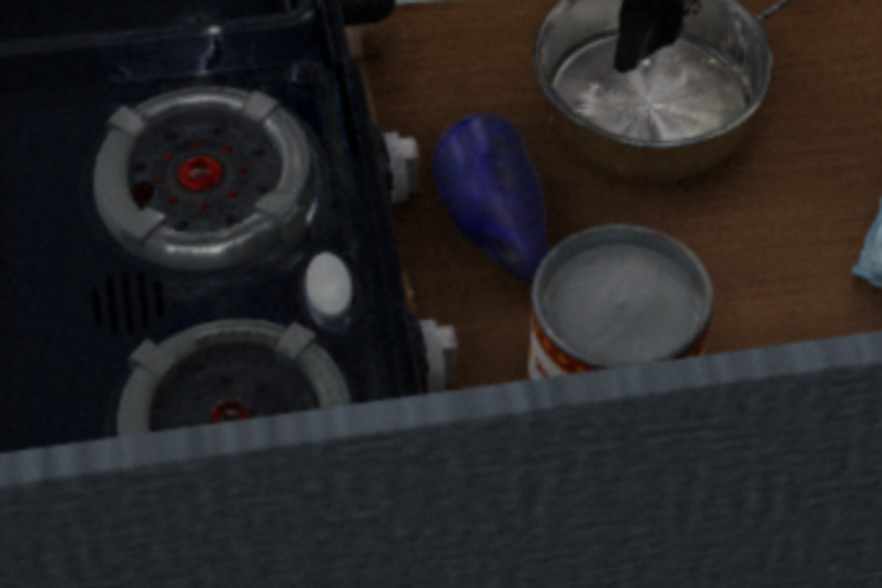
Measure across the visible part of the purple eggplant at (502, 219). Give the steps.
True size ≈ 7.1 cm
Edges: (462, 119), (528, 283)
Size in pixels = √((528 − 462)² + (283 − 119)²) = 177 px
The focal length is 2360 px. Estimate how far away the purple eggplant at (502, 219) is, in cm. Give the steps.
Distance from the camera = focal length × true size ÷ size in pixels = 2360 × 7.1 ÷ 177 = 94.7 cm
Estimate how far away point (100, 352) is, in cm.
84.7
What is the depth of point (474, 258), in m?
0.936
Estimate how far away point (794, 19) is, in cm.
103.3
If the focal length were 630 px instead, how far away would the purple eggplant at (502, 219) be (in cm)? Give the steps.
Distance from the camera = focal length × true size ÷ size in pixels = 630 × 7.1 ÷ 177 = 25.3 cm
